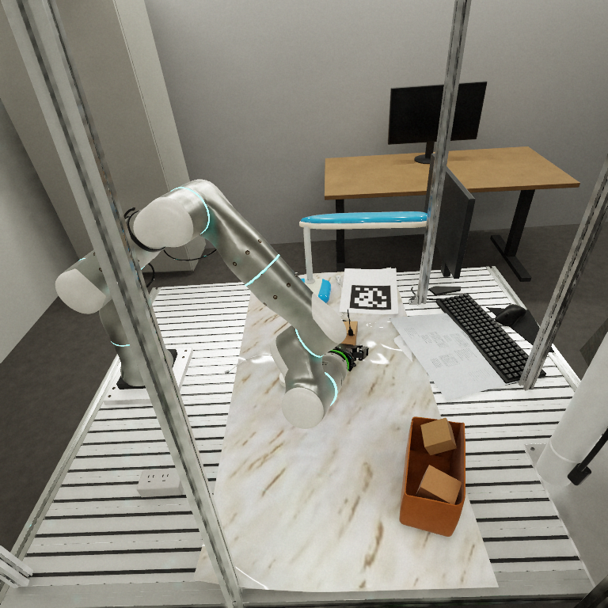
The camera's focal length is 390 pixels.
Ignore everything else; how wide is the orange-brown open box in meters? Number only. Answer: 0.13
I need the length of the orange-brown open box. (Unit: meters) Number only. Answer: 0.24
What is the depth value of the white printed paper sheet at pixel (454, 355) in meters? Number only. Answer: 1.24
